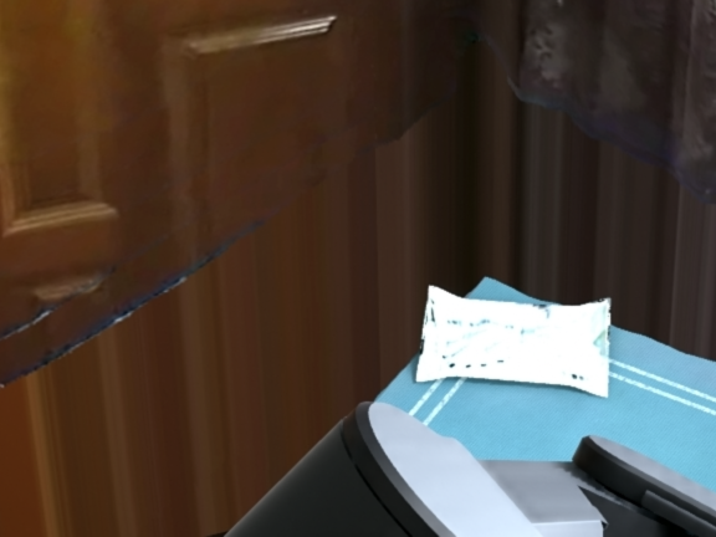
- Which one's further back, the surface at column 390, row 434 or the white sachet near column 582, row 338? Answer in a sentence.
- Of the surface at column 390, row 434 and the white sachet near column 582, row 338, the more remote from the camera is the white sachet near column 582, row 338.
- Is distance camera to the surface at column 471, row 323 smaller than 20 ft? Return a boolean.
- true
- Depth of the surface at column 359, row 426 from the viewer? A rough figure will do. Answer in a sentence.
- From the viewpoint of this photo, the surface at column 359, row 426 is 4 ft away.
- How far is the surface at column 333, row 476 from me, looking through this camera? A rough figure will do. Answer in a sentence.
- Looking through the camera, the surface at column 333, row 476 is about 4 ft away.
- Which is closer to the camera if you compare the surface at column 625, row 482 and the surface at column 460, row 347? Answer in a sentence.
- Out of the surface at column 625, row 482 and the surface at column 460, row 347, closest to the camera is the surface at column 625, row 482.
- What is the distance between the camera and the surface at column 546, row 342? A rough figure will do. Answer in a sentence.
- The camera is separated from the surface at column 546, row 342 by 7 ft.
